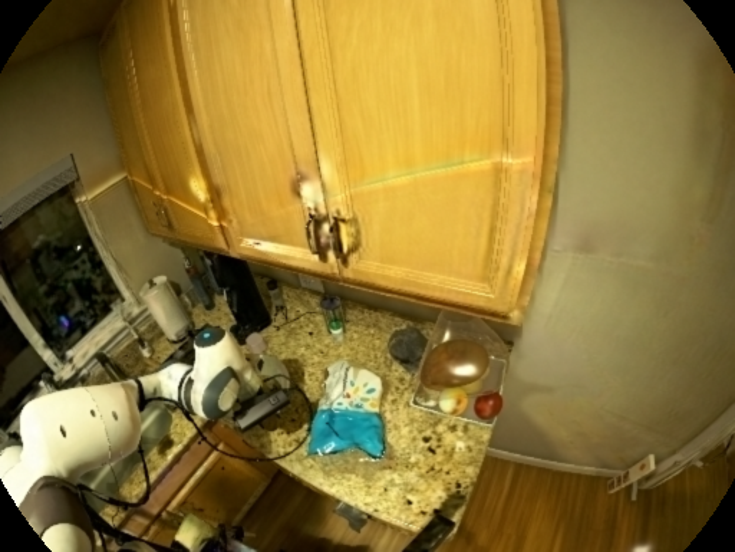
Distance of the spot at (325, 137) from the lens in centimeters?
42.5 centimetres.
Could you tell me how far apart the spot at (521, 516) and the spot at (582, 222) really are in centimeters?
156.3 centimetres.
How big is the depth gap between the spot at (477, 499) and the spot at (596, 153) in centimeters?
72.5 centimetres.
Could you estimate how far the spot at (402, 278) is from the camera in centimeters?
52.1 centimetres.
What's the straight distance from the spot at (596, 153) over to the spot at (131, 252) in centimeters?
173.2 centimetres.
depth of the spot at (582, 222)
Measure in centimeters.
57.3 centimetres.
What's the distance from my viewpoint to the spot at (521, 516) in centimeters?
103.7 centimetres.
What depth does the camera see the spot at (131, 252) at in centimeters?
103.7 centimetres.
